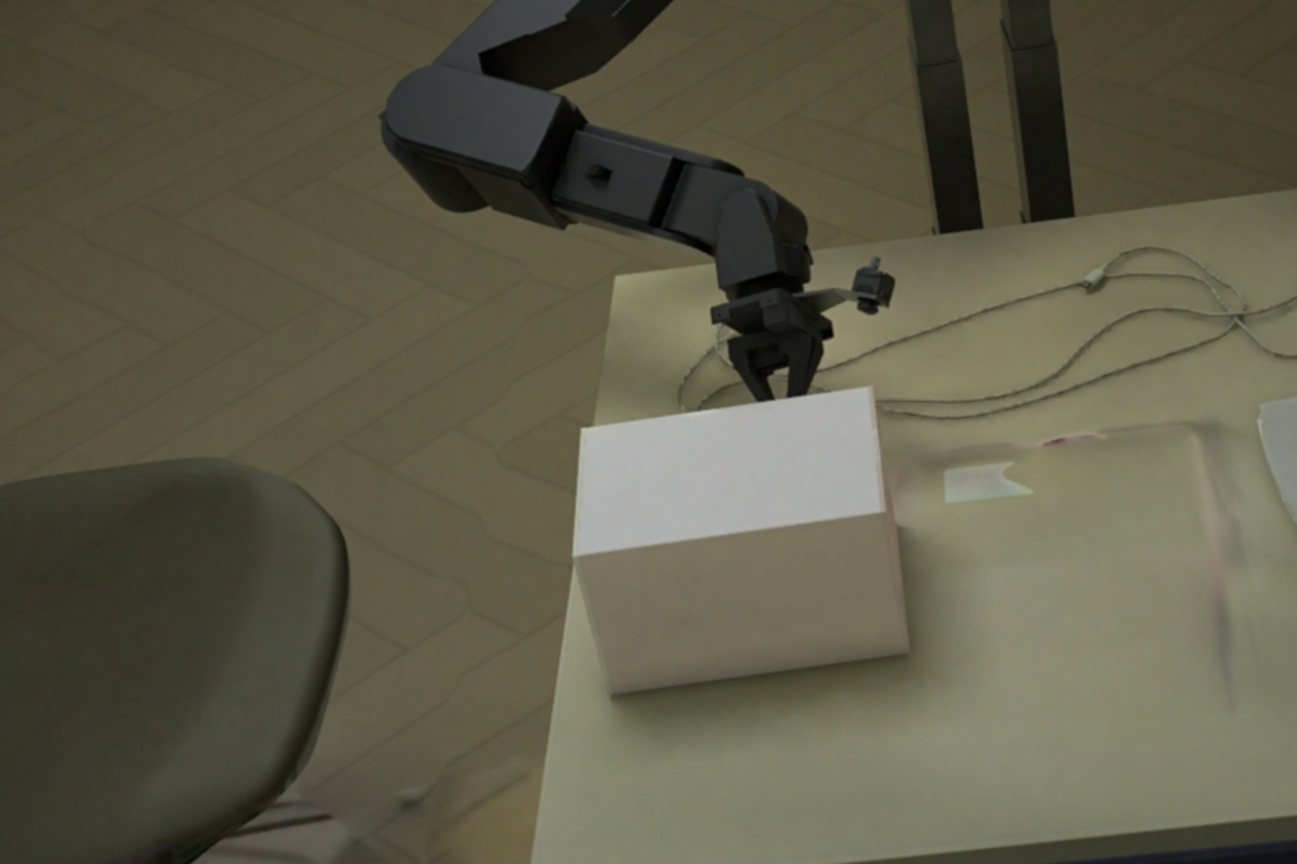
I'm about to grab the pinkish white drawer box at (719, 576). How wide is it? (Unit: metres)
0.23
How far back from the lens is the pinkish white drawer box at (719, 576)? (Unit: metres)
1.81
